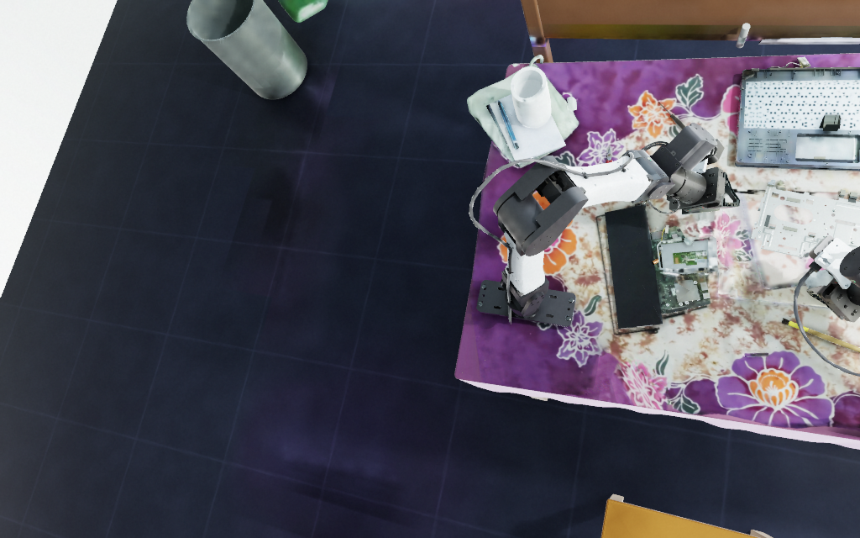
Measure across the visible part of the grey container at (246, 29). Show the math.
Physical size ≈ 26.5 cm
Opposite edges: (226, 64), (272, 13)
Apparent size = sqrt((272 - 226)^2 + (64 - 13)^2) = 69 px
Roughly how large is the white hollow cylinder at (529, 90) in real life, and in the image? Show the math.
Physical size ≈ 13.6 cm
Opposite edges: (525, 67), (537, 127)
Apparent size = sqrt((537 - 525)^2 + (127 - 67)^2) = 61 px
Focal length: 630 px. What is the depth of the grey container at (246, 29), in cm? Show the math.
Distance = focal length * physical size / apparent size = 630 * 26.5 / 69 = 242.0 cm
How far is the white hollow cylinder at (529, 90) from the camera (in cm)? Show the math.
Distance = focal length * physical size / apparent size = 630 * 13.6 / 61 = 140.5 cm
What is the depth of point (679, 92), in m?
1.363
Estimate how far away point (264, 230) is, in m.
2.488
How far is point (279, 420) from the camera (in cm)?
223.6
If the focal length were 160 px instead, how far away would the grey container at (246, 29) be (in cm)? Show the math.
Distance = focal length * physical size / apparent size = 160 * 26.5 / 69 = 61.4 cm
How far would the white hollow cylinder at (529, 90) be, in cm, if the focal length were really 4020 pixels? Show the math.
Distance = focal length * physical size / apparent size = 4020 * 13.6 / 61 = 896.3 cm
